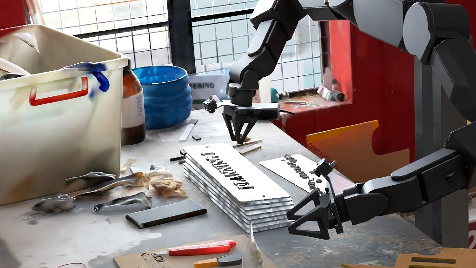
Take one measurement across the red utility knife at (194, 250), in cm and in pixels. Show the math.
True size: about 14.3 cm
Edge pixels: (168, 254), (235, 245)
Size in pixels = sqrt((235 - 168)^2 + (254 - 245)^2) = 68 px
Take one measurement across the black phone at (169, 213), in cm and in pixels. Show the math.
True size: about 17.0 cm
Edge pixels: (130, 222), (201, 206)
Size in pixels = sqrt((201 - 130)^2 + (222 - 206)^2) = 73 px
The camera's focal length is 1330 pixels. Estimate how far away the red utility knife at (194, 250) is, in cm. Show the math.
Distance from the camera = focal length * true size / size in pixels = 1330 * 14.3 / 68 = 279.7 cm
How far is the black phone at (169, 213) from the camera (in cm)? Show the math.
Distance from the camera = focal length * true size / size in pixels = 1330 * 17.0 / 73 = 309.7 cm
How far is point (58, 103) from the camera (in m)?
3.108
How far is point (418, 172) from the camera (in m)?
2.582
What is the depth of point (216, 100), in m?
3.867
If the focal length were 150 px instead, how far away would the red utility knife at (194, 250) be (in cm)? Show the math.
Distance from the camera = focal length * true size / size in pixels = 150 * 14.3 / 68 = 31.5 cm
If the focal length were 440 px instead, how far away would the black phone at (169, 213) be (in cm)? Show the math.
Distance from the camera = focal length * true size / size in pixels = 440 * 17.0 / 73 = 102.5 cm
